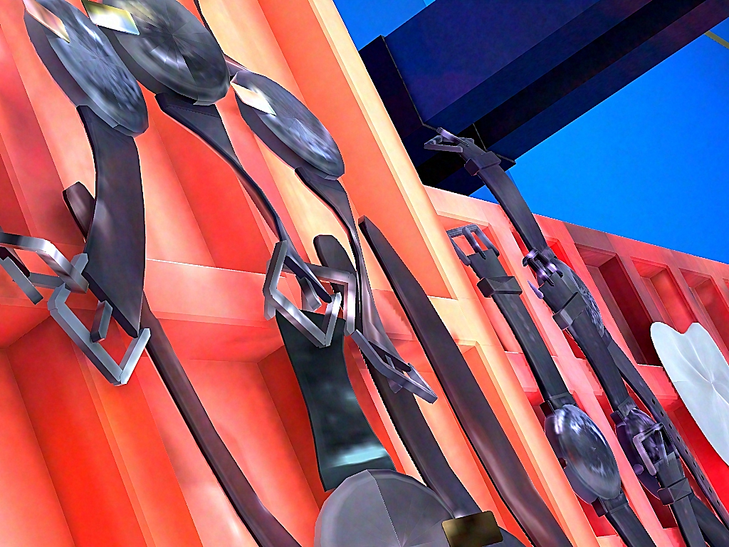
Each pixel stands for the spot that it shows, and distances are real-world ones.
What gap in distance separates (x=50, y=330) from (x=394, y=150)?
0.236 meters

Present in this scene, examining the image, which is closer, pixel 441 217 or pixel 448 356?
pixel 448 356

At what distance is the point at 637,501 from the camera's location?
72.2 centimetres

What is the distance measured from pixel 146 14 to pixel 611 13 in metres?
0.744

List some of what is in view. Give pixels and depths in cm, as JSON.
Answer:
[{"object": "watch", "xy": [84, 78], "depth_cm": 44.6}, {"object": "watches", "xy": [458, 392], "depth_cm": 54.5}]

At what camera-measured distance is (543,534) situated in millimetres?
535

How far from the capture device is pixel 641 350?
0.869 metres

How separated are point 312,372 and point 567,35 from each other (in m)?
0.779

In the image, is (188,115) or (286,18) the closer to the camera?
(188,115)

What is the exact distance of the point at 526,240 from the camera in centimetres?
77.7

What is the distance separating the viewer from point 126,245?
41.6cm

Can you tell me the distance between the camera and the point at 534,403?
71.6 centimetres

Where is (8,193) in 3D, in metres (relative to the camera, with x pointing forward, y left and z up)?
(0.409, 0.083, 0.019)

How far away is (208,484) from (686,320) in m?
0.538

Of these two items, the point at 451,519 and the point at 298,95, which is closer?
the point at 451,519

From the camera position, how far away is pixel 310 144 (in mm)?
534

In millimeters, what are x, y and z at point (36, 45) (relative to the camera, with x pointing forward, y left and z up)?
(446, 84, 58)

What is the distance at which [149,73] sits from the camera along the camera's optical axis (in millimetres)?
480
